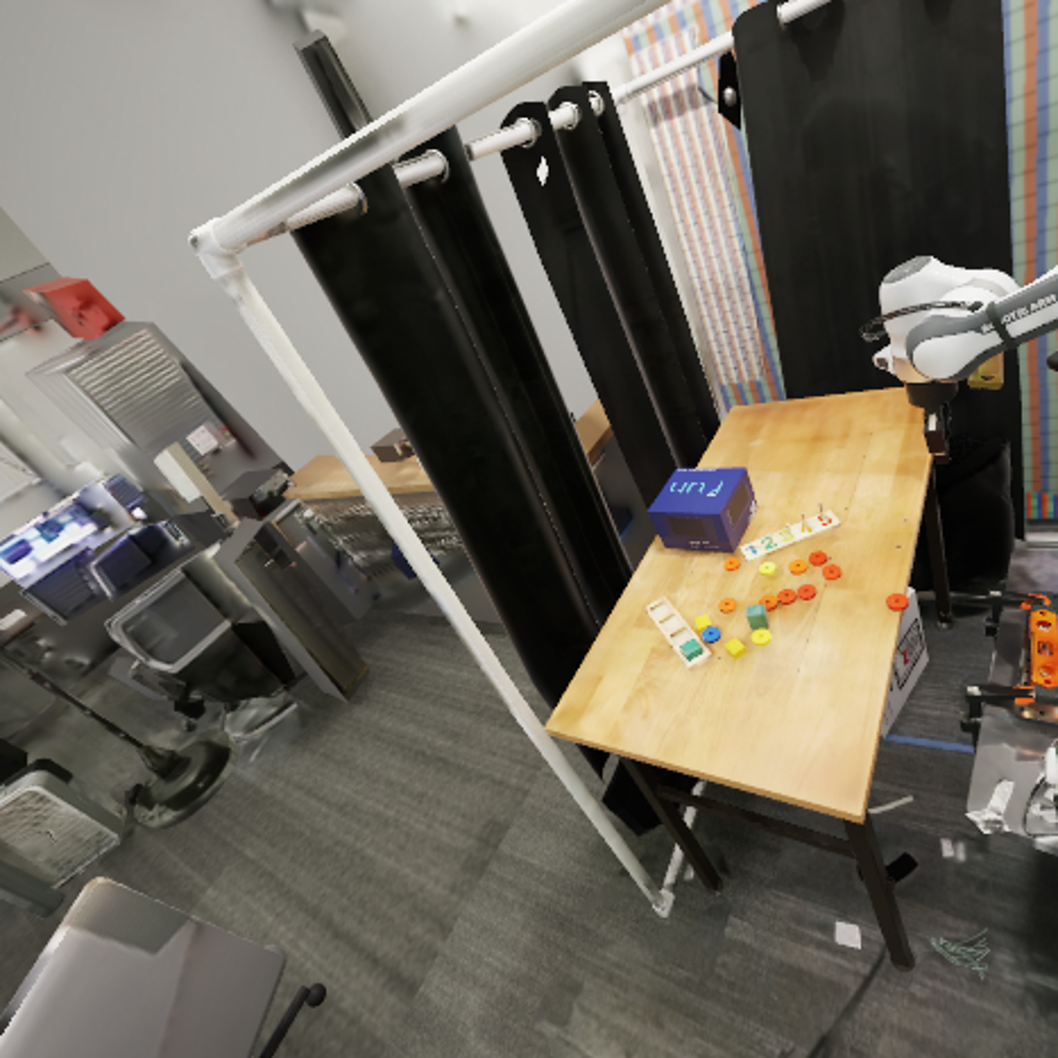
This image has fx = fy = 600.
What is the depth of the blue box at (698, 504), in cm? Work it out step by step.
True size ≈ 22.5 cm
Endpoints: (653, 504), (749, 504)
Size in the image = 749 - 653 = 96 px
Distance from the camera = focal length · true size / size in the image = 600 · 22.5 / 96 = 140.6 cm
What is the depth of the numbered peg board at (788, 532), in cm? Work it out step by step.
True size ≈ 21.7 cm
Endpoints: (742, 552), (833, 513)
Size in the image = √((833 - 742)² + (552 - 513)²) = 99 px
Distance from the camera = focal length · true size / size in the image = 600 · 21.7 / 99 = 131.5 cm
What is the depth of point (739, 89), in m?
1.441
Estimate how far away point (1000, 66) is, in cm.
123.3
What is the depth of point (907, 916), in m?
1.446
